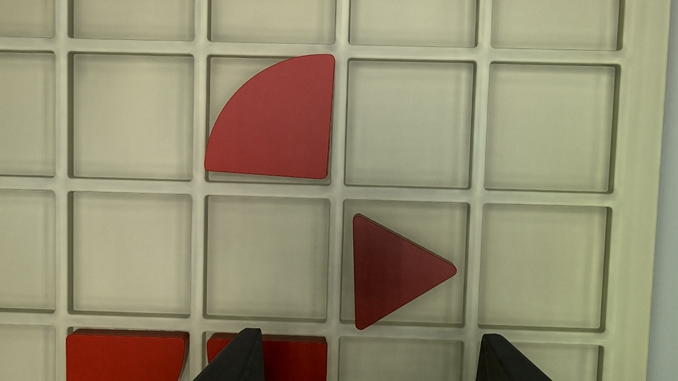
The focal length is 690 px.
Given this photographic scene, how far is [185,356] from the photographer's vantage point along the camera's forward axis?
147mm

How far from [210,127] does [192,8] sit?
0.083ft

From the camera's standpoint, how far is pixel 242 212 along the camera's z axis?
5.81 inches

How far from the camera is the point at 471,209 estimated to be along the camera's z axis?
14.3 cm

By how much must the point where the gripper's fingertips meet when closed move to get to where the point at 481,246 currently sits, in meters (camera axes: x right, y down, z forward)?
(0.025, -0.016, 0.031)

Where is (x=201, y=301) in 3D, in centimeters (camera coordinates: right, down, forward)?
(-2.9, 2.4, 14.7)

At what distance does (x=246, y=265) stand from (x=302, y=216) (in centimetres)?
1.6

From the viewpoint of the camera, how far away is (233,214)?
14.8cm

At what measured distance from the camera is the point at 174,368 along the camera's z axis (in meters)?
0.145

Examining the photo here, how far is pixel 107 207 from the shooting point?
0.148m

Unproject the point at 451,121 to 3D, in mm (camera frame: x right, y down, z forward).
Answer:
(24, -15, 145)

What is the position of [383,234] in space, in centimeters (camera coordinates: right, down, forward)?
(0.9, 0.9, 14.1)

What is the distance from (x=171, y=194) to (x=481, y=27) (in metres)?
0.074

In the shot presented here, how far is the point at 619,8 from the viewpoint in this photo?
0.141m

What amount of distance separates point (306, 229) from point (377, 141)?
0.080ft

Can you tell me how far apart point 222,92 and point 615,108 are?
0.270ft

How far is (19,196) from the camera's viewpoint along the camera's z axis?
5.86 inches

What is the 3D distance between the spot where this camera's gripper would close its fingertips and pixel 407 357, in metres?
0.036

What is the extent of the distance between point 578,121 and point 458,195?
0.029 meters

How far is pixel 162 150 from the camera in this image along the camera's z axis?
14.7 centimetres

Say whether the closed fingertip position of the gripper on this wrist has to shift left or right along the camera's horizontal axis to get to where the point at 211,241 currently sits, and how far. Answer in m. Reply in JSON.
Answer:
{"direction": "left", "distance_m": 0.033}
